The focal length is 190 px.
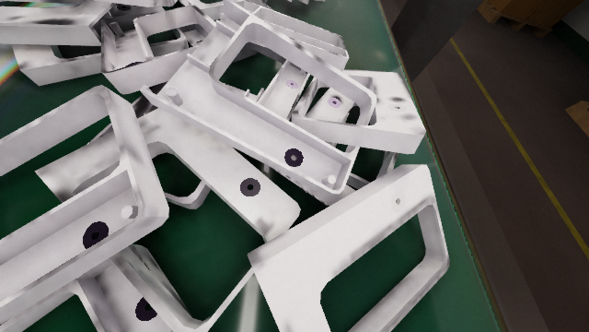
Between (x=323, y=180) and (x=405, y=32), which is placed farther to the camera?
(x=405, y=32)

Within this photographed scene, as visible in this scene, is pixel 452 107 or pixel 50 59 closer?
pixel 50 59

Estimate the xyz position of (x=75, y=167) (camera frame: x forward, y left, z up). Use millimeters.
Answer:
(80, 95, -1)

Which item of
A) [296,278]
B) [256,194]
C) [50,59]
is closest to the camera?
[296,278]

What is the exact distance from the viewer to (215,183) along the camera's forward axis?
89mm

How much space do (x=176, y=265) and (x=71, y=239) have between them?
0.04m

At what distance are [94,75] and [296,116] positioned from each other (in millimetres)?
150

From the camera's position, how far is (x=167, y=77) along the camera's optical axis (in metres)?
0.10

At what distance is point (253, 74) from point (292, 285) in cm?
15.8

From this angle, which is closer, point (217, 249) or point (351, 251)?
point (351, 251)

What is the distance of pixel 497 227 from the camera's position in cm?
105.7

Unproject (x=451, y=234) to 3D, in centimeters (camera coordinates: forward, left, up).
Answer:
(12.6, -10.7, -4.7)

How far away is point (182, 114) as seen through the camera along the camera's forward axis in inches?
3.08

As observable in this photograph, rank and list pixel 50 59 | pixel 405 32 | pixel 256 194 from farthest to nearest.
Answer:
pixel 405 32
pixel 50 59
pixel 256 194

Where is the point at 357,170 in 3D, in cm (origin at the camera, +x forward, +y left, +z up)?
(13.6, -4.6, -0.3)

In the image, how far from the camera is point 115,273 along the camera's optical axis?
0.08 meters

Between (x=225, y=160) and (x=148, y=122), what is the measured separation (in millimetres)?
45

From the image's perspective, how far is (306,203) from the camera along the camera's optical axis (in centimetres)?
11.7

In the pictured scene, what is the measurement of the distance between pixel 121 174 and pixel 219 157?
1.53 inches

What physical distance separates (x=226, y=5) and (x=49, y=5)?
0.18m

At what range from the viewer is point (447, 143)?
1.31 m

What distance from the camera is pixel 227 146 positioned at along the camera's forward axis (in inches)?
3.92

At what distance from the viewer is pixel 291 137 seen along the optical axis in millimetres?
97
